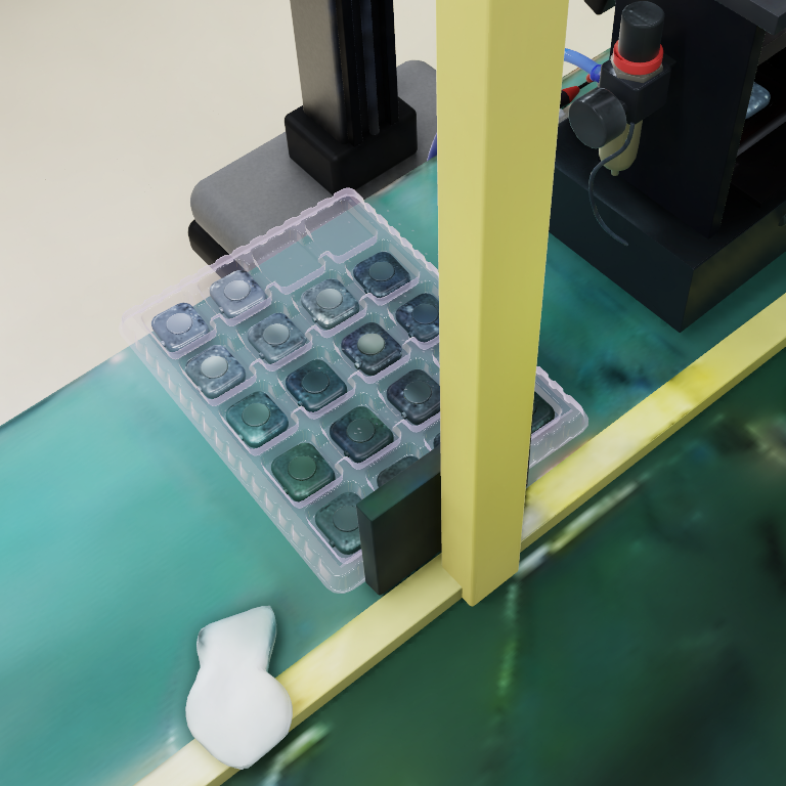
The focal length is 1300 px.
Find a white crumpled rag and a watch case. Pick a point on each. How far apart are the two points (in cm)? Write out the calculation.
White crumpled rag: at (227, 698), depth ≈ 89.7 cm
Watch case: at (361, 448), depth ≈ 101.2 cm
Offset in the image plane ≈ 18.9 cm
Depth offset = 101.2 - 89.7 = 11.5 cm
Total distance = sqrt(offset in the image plane^2 + depth offset^2) = sqrt(18.9^2 + 11.5^2) = 22.1 cm
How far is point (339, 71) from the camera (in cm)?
177.2
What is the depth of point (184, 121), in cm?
234.4
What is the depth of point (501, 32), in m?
0.538
